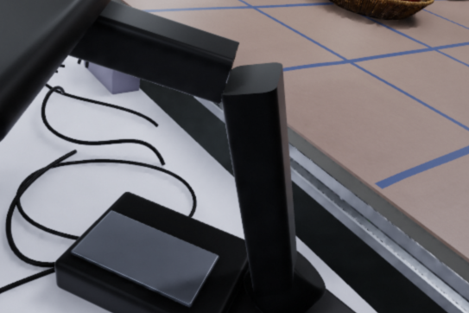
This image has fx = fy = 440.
Q1. Any idea how far the black rectangular box seen at (117,233) is from the brown wicker basket seen at (365,0) in cm? No need to be exact. Leave out the unit.
A1. 73

Q2. How long is the black rectangular box, as best you can tell in cm? No need to be exact. Leave out the unit.
A2. 11

Q3. Say the depth of the black rectangular box. Answer in cm. No need to be exact. Leave out the unit.
A3. 40

